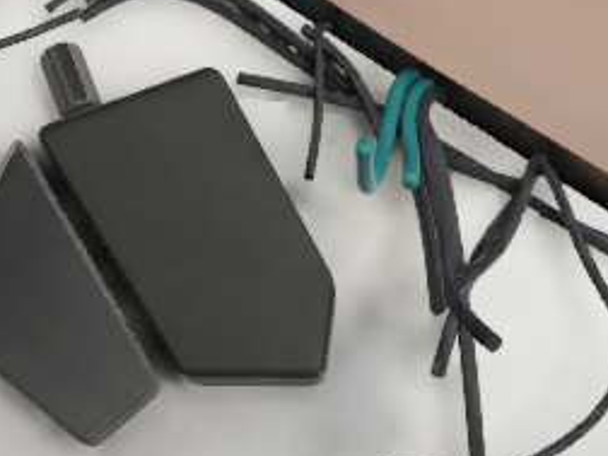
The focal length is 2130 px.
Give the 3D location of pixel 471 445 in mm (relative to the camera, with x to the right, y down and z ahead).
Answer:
(53, 69, 674)

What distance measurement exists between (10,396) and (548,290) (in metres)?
0.182

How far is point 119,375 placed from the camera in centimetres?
68.1

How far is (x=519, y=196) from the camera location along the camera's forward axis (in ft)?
2.300

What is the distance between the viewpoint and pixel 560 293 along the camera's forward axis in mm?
708

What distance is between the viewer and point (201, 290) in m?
0.686

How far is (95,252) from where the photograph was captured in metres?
0.714

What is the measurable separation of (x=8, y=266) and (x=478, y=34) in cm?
17.4

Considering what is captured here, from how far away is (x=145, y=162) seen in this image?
69.4 centimetres

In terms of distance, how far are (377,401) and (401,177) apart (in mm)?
76

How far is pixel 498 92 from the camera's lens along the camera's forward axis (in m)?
0.709

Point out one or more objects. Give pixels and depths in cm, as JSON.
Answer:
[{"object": "black power brick", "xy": [194, 249], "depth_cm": 68.9}]

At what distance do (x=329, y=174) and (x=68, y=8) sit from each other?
0.106 meters

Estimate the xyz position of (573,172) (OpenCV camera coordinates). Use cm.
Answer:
(9.2, -1.9, 73.0)

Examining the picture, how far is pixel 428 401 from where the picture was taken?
702 millimetres
